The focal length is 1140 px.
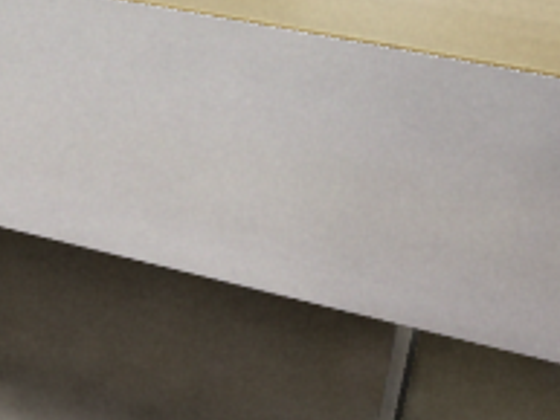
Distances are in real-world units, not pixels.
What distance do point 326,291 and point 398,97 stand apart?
0.022 m

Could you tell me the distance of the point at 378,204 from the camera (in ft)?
0.386

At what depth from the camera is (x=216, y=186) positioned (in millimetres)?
122

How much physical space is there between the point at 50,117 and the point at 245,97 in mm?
23

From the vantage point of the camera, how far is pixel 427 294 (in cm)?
11.8

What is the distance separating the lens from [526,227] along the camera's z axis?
0.373ft

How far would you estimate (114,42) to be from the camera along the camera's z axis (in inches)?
4.82

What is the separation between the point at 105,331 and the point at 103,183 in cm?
3.3

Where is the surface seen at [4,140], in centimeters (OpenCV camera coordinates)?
(-3.1, -0.8, 12.9)

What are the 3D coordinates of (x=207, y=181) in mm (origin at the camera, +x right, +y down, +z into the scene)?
(-8, -3, 123)

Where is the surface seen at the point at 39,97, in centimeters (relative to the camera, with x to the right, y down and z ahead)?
(-2.7, -1.2, 12.6)

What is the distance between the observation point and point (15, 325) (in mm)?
157

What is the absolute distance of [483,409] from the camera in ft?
0.466

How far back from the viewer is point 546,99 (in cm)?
11.1

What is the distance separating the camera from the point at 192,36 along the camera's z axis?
120mm
